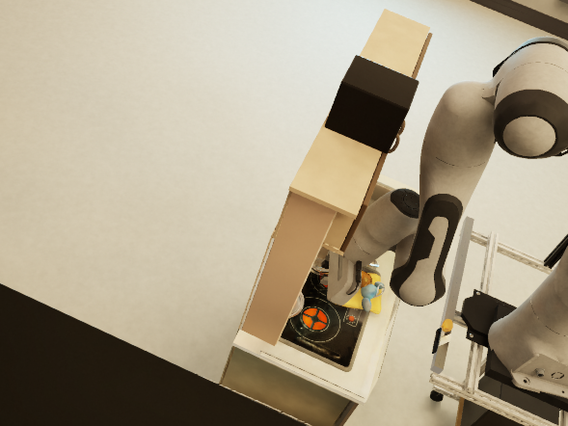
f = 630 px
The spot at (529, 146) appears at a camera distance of 2.8 feet.
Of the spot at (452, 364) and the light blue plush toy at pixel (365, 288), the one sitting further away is the spot at (452, 364).
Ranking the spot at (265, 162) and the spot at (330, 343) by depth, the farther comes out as the spot at (265, 162).
